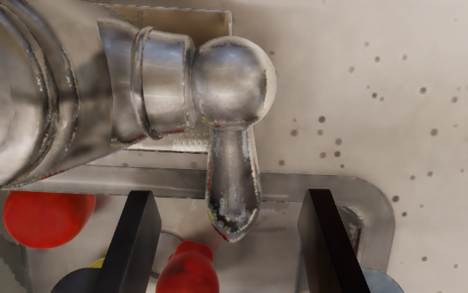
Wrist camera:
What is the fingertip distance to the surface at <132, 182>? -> 0.05 m away.
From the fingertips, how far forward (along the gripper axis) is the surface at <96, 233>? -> 0.05 m forward.
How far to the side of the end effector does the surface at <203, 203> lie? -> 0.02 m to the left to line up with the surface at <203, 203>.
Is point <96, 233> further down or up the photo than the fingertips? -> Point <96, 233> is further down in the photo.
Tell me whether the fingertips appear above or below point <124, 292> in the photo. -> In the photo, the fingertips are above point <124, 292>.
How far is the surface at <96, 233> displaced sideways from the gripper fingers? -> Something like 0.10 m to the left.
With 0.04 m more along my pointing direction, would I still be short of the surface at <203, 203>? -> Yes
